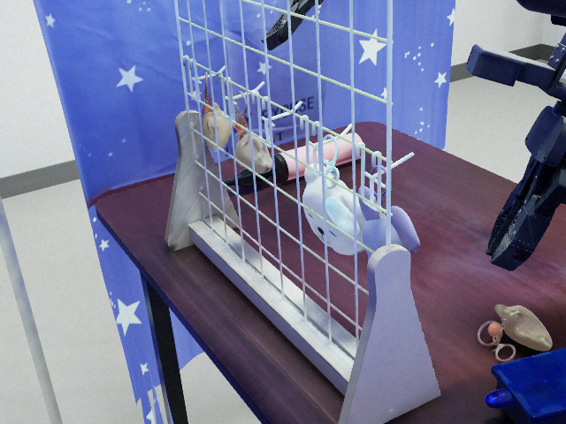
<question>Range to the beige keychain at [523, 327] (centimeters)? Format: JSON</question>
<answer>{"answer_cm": 78.6}</answer>
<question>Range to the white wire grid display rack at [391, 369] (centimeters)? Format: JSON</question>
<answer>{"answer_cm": 68.8}</answer>
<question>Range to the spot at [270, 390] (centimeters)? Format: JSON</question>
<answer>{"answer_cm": 76.9}</answer>
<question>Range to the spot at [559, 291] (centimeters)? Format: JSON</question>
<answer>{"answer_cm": 89.7}</answer>
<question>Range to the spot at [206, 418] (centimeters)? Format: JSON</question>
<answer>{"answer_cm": 179.4}</answer>
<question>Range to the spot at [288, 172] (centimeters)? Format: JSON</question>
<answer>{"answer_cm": 121.3}</answer>
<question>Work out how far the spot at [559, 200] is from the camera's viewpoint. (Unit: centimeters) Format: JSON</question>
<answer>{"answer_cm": 70.2}</answer>
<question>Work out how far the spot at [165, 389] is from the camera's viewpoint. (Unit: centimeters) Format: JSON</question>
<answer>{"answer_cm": 135.8}</answer>
